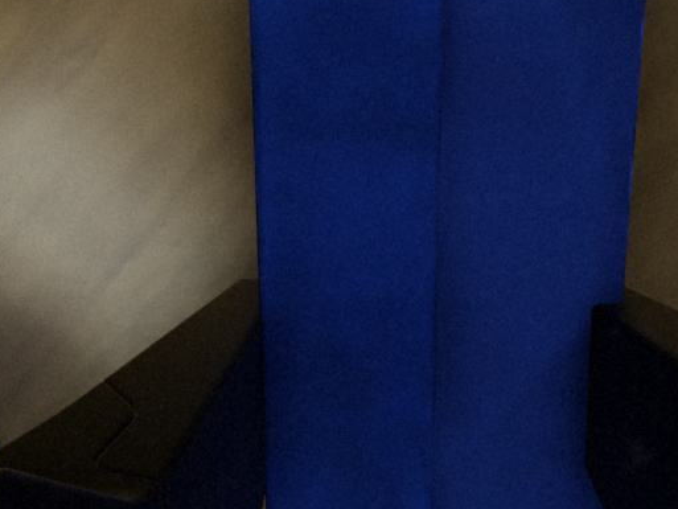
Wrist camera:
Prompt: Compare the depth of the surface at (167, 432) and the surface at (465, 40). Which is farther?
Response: the surface at (465, 40)

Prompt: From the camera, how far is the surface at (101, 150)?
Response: approximately 13.8cm

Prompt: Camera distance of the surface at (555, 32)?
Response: approximately 8.8cm

